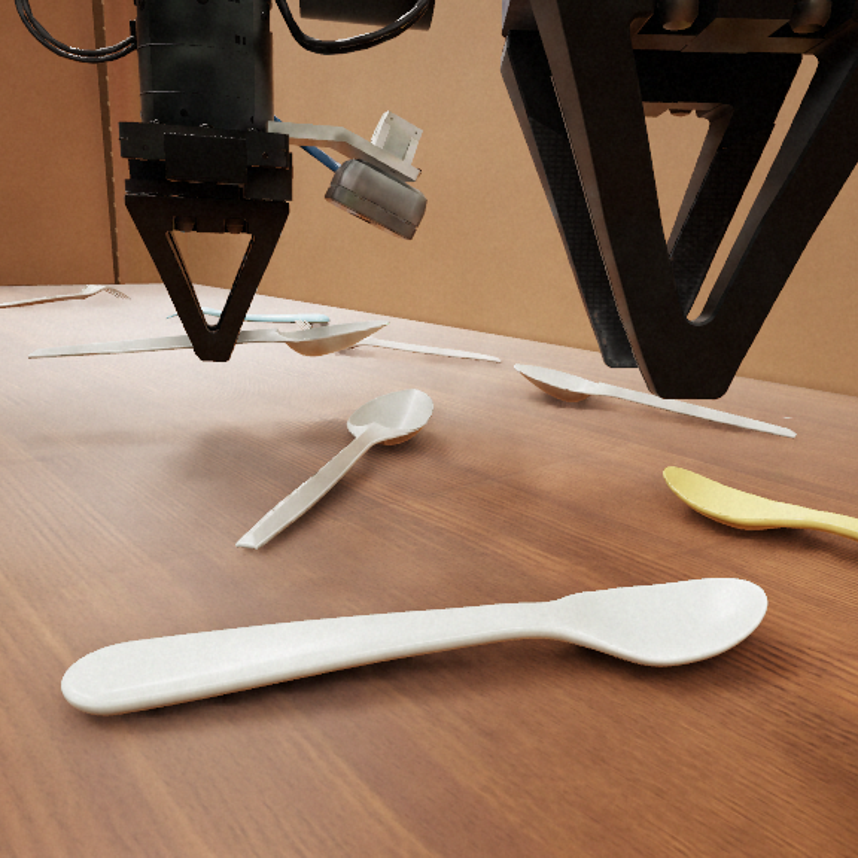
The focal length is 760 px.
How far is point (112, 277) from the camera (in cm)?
110.1
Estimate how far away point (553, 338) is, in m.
0.703
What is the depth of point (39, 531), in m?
0.238
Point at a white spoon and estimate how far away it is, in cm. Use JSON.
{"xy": [729, 618], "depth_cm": 18.7}
